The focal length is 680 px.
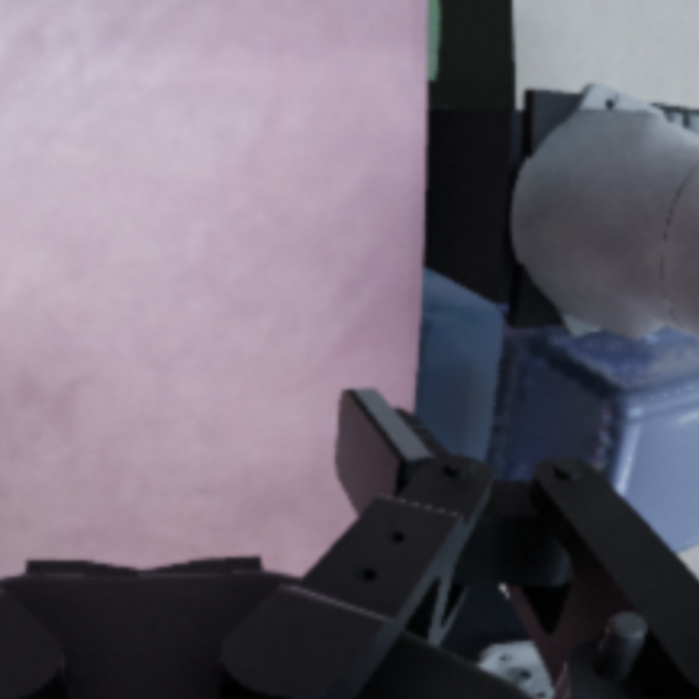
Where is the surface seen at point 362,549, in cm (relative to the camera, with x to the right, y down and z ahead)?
(0.2, 2.4, 8.2)

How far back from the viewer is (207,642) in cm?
7.1

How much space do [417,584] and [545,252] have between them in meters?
0.413

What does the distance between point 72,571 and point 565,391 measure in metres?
0.583

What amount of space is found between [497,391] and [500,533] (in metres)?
0.622

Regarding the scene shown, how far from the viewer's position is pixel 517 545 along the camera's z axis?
111mm

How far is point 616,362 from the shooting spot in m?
0.611

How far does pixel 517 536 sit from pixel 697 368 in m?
0.567

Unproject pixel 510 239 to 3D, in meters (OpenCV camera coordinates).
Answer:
(0.119, -0.075, 0.490)

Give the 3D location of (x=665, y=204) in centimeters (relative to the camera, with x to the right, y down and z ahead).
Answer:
(18.1, -7.1, 35.5)

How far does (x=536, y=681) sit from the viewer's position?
62.0 cm

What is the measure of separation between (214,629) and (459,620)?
2.257ft

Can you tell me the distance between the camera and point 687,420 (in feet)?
1.891

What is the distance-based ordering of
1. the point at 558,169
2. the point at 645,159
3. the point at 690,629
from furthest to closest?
the point at 558,169 > the point at 645,159 > the point at 690,629

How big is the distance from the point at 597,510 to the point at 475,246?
0.445 metres

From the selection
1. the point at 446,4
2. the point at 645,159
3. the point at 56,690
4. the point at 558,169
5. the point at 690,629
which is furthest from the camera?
the point at 446,4

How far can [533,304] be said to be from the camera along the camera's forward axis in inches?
19.62

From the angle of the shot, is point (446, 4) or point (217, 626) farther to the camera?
point (446, 4)

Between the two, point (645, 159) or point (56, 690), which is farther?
point (645, 159)

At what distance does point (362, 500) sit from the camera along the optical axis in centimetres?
13.8

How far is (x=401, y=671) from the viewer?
7.0cm

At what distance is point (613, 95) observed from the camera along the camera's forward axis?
1.535 feet

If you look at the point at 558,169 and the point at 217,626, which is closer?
the point at 217,626
